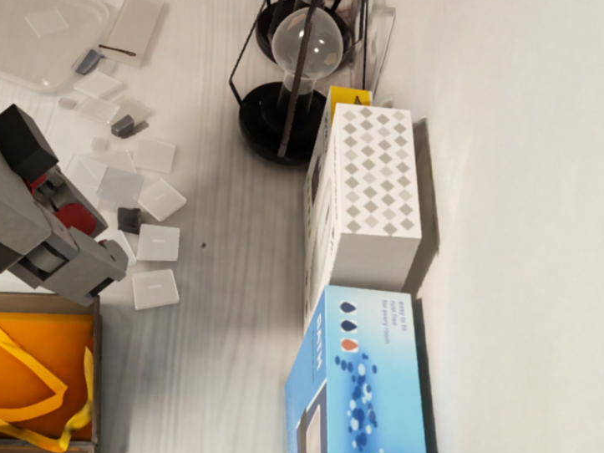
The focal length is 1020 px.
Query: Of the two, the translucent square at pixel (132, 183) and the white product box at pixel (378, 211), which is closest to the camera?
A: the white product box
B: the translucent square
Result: A
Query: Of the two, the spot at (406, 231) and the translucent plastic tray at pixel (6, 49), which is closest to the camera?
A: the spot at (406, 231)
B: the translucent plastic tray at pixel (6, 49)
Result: A
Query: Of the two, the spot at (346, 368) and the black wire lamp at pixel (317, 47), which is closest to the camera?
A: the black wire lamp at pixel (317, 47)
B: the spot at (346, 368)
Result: B
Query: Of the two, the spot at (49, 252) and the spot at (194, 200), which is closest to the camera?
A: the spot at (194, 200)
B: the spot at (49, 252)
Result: B
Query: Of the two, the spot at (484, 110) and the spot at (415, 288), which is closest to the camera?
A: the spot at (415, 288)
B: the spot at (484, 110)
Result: B
